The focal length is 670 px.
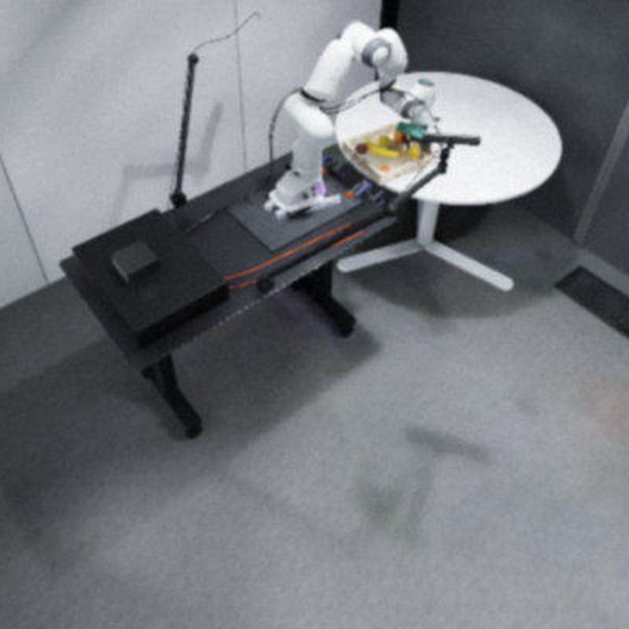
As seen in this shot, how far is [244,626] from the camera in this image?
2.394 m

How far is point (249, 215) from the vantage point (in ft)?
8.333

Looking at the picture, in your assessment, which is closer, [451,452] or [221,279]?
[221,279]

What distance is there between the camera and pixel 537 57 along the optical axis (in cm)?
313.1

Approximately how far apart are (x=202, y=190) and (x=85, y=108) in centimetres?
91.5

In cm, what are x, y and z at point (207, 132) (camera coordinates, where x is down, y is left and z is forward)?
(-94.9, 55.8, 333.3)

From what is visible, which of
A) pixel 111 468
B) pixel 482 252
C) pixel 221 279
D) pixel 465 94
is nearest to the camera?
pixel 221 279

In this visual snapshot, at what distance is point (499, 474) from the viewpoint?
2.760 meters

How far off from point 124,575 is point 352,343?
1329 mm

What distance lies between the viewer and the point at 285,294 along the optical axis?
10.854 ft

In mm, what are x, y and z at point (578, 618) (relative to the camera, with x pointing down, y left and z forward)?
(997, -876, 2450)

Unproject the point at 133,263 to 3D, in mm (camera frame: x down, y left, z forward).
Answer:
(-175, 604, 2189)

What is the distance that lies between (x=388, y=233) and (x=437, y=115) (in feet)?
3.392

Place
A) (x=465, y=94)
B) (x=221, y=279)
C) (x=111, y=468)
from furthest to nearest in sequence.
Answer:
(x=465, y=94)
(x=111, y=468)
(x=221, y=279)

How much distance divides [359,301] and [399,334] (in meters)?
0.265

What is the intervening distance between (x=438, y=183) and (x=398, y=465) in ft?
3.748

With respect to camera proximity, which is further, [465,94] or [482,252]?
[482,252]

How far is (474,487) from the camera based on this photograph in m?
2.724

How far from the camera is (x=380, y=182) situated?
2.700 meters

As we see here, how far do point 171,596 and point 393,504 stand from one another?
0.864 m

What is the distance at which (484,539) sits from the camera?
2.603m

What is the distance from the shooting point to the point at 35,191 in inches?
113.93
